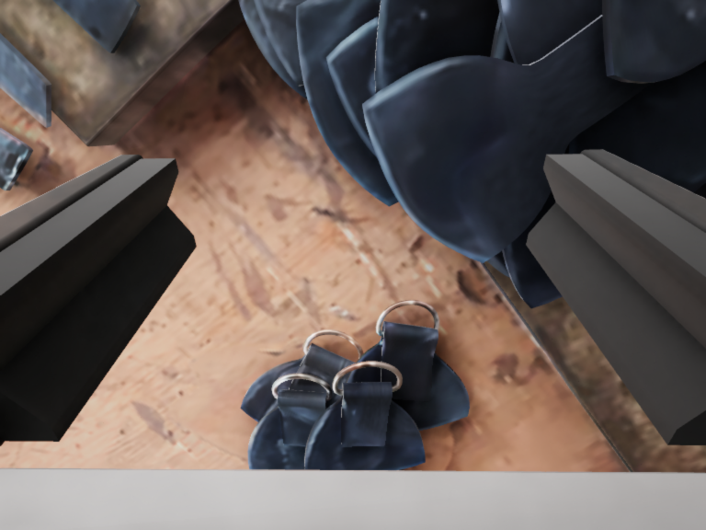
**The leather fob at pixel (x=395, y=441) and the leather blank at pixel (x=490, y=160): distance in centimeters? Roughly is fine.**
~12 centimetres

**Please tell me the depth of the surface at (x=236, y=479) as seen from the camera. (Unit: centimeters) Roughly is fine.**
~3 centimetres

**depth of the leather blank at pixel (x=490, y=160)
(Unit: centimeters) Roughly is fine.**
~10 centimetres

**The dark flat blank at pixel (x=36, y=89) — depth in centimeters? Roughly is fine.**
~13 centimetres

**Tell me the distance between the camera and the surface at (x=13, y=102). (Unit: centimeters) Roughly is fine.**
~15 centimetres

**Say the depth of the surface at (x=223, y=451). (Unit: centimeters) Roughly is fine.**
~19 centimetres

**Check which of the surface at (x=460, y=73) and the leather fob at pixel (x=395, y=441) is farther from the camera.**
the leather fob at pixel (x=395, y=441)

**Estimate the camera's range to the surface at (x=529, y=220). (Unit: centimeters) Roughly is fine.**
~11 centimetres

